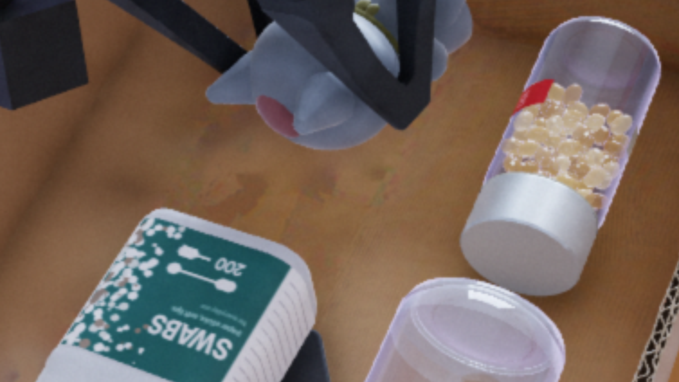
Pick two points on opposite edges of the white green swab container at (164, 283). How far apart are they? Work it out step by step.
Actual span: about 6.5 cm
Opposite edges: (113, 262), (289, 365)
Span in the image = sqrt((289 - 113)^2 + (365 - 262)^2) = 204 px
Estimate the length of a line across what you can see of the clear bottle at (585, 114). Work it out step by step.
Actual span: about 4.0 cm
Opposite edges: (524, 89), (637, 136)
Span in the image = sqrt((637 - 524)^2 + (136 - 89)^2) = 122 px
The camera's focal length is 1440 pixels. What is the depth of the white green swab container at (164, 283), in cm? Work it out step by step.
Distance = focal length * actual span / span in the image = 1440 * 6.5 / 204 = 45.9 cm
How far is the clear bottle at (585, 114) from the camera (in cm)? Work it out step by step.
Distance = focal length * actual span / span in the image = 1440 * 4.0 / 122 = 47.2 cm
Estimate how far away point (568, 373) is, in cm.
46.1
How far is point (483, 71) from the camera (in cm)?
53.7
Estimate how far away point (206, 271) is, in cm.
45.1
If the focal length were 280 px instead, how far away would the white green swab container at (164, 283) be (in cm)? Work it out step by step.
Distance = focal length * actual span / span in the image = 280 * 6.5 / 204 = 8.9 cm
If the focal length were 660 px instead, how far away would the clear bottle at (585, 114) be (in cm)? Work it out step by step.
Distance = focal length * actual span / span in the image = 660 * 4.0 / 122 = 21.6 cm
